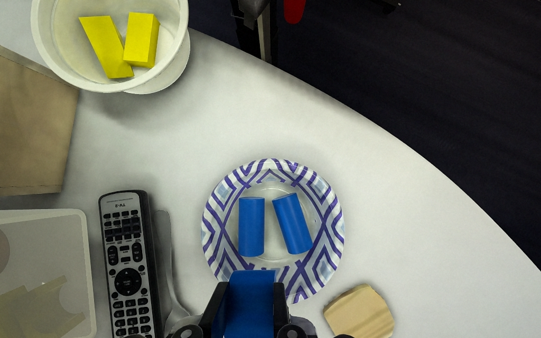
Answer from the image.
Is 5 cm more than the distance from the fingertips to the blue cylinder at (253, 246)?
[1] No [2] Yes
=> [1]
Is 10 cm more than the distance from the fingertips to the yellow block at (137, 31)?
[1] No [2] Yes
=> [1]
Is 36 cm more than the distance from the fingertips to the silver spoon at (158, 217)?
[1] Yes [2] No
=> [1]
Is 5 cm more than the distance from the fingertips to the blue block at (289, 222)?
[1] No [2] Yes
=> [1]
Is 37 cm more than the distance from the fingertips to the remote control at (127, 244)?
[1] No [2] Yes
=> [2]
